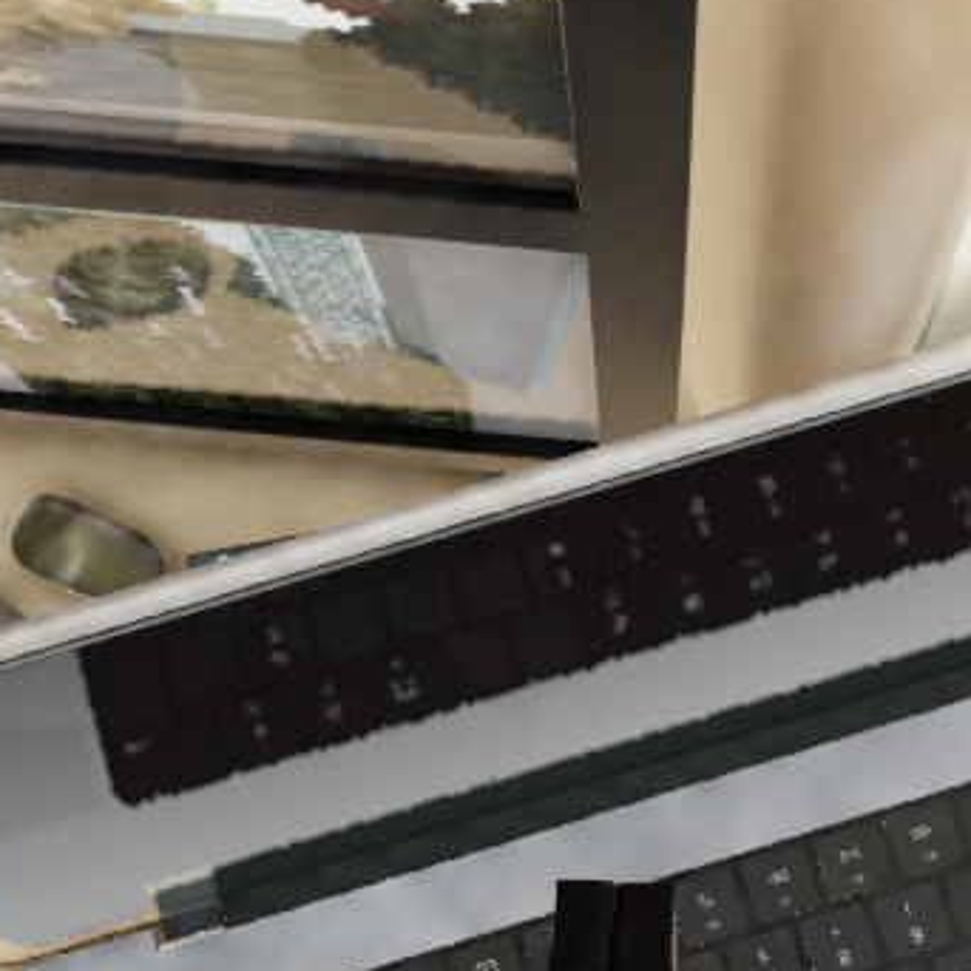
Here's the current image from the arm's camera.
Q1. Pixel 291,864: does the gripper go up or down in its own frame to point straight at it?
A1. down

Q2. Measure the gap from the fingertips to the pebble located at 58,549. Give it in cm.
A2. roughly 26.8 cm

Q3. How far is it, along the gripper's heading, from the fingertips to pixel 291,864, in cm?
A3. roughly 17.6 cm

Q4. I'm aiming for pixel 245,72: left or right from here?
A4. left

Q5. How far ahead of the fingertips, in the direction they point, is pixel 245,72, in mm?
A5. roughly 99 mm

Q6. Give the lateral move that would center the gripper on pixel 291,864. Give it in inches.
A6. left 3.3 in

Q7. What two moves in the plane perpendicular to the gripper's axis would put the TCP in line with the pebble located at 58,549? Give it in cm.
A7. left 14.6 cm and down 1.5 cm

